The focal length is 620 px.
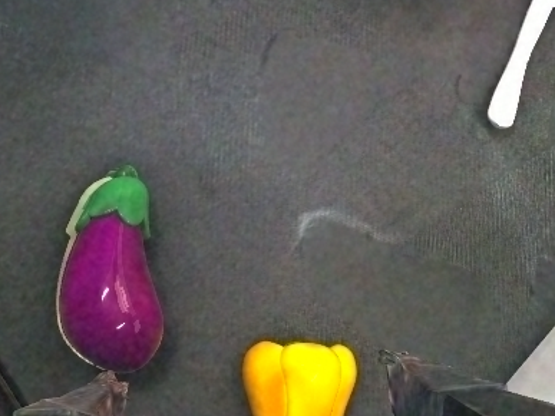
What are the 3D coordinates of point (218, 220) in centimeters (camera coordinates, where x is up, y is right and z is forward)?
(-0.5, -2.6, 27.7)

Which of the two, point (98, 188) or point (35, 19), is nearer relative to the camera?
point (98, 188)

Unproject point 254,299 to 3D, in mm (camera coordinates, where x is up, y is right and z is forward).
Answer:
(-40, -10, 274)

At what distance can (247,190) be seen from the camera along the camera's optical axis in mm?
280

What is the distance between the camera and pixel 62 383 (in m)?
0.257

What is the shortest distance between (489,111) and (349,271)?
0.099 m

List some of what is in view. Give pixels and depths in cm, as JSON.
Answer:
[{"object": "toy eggplant", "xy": [118, 294], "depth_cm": 23.1}]

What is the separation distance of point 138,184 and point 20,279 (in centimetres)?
6.6

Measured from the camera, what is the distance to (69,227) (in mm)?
252

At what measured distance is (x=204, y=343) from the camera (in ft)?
0.880

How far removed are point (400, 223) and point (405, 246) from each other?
1.1 cm

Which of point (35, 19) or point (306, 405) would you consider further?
point (35, 19)

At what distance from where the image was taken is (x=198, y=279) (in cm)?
27.2

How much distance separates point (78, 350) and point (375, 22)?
198mm

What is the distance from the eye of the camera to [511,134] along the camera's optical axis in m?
0.302

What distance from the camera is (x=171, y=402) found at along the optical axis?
0.263 meters

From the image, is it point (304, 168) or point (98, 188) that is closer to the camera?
point (98, 188)

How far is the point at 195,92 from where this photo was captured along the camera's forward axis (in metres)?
0.283
